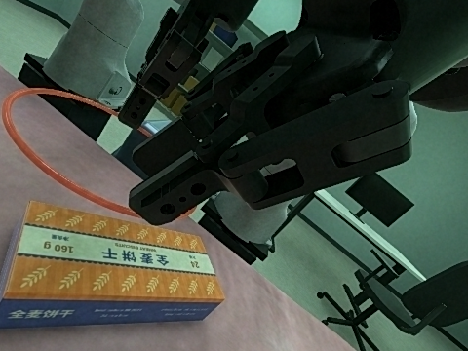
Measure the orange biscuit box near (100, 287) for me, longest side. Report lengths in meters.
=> 0.197
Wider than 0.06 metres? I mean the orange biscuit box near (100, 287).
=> Yes.
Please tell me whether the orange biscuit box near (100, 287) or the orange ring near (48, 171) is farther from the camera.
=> orange biscuit box
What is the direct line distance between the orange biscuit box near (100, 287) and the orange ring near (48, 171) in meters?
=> 0.119
